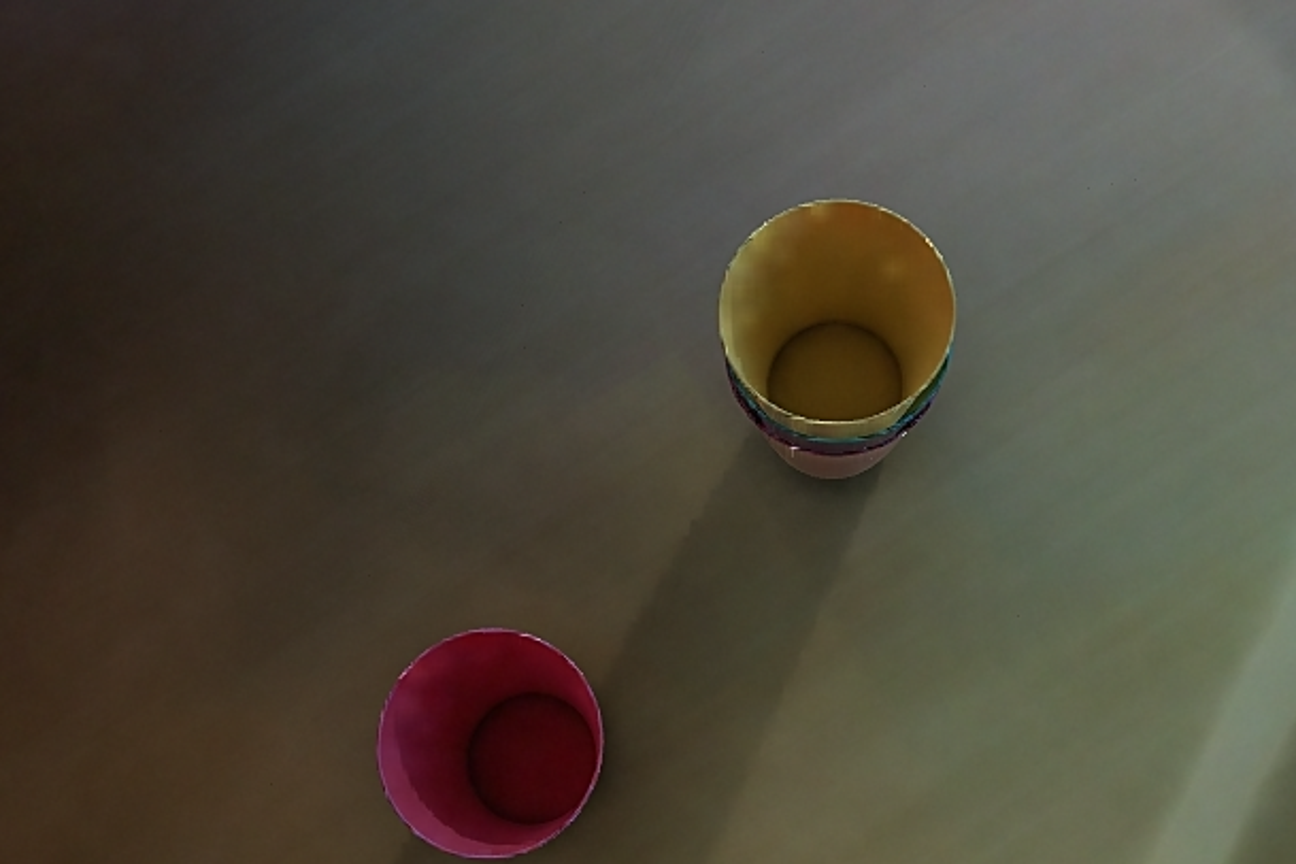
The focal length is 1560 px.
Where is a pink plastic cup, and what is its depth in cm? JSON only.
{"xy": [475, 737], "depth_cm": 59.8}
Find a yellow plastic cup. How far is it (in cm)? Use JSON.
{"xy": [871, 296], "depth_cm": 55.7}
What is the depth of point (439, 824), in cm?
53.2
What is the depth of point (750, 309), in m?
0.535
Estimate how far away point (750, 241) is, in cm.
50.5
